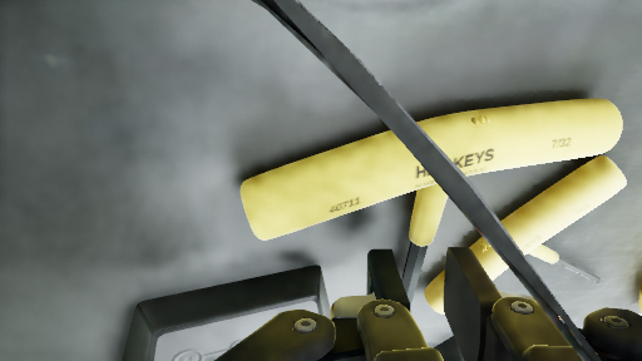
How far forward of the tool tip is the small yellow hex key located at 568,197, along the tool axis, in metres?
0.013
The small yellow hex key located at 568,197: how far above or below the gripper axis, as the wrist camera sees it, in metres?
0.023 up
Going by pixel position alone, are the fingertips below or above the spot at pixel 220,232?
below
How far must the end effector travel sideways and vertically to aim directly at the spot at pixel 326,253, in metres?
0.028 left, 0.007 up
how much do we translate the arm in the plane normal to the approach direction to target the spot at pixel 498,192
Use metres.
0.029 right, 0.024 up
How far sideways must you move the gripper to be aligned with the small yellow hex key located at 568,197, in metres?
0.050 right
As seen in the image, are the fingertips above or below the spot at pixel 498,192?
below
